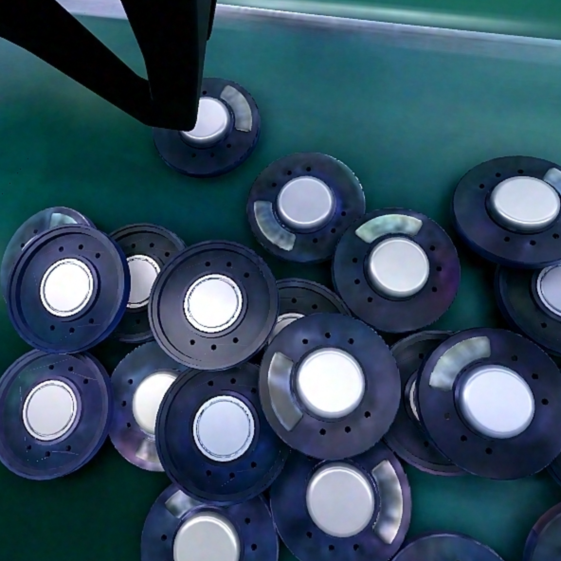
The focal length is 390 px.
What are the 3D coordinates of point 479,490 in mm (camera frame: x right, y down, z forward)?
(53, 56, 102)

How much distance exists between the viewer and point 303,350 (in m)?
0.103

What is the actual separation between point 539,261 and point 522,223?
0.011 meters

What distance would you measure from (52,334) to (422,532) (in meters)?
0.115

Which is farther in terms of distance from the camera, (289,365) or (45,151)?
(45,151)

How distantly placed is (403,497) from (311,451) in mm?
29

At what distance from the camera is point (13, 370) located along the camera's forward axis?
0.115 meters

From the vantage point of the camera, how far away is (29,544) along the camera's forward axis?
109mm

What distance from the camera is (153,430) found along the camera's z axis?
10.7 cm

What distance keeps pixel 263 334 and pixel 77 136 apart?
0.102 meters

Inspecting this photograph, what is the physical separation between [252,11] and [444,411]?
15.2 cm

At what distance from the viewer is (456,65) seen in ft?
0.436

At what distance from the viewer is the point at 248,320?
0.352 feet

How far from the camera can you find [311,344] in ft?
0.338

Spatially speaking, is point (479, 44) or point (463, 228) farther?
point (479, 44)

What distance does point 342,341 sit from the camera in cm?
10.3

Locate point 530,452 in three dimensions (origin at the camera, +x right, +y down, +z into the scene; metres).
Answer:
(0.061, 0.042, 0.094)

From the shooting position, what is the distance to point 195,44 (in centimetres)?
6.3

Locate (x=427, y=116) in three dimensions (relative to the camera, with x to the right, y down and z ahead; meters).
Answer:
(0.049, -0.055, 0.129)

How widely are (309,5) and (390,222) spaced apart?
94mm
